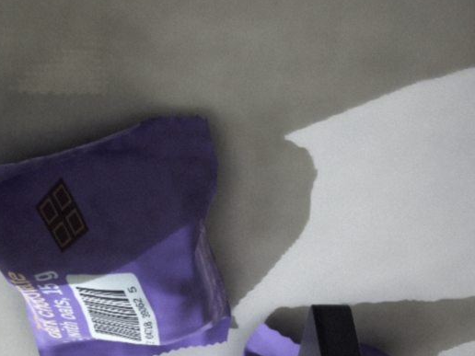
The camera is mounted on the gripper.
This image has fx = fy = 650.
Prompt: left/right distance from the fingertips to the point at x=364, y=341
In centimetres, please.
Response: 6.1 cm right

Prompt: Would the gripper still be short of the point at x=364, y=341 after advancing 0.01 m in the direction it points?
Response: Yes

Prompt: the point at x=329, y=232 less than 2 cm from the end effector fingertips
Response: No

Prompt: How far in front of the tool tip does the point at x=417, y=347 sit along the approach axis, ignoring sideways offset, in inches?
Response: 0.8 in

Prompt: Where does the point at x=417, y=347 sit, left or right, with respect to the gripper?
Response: Right

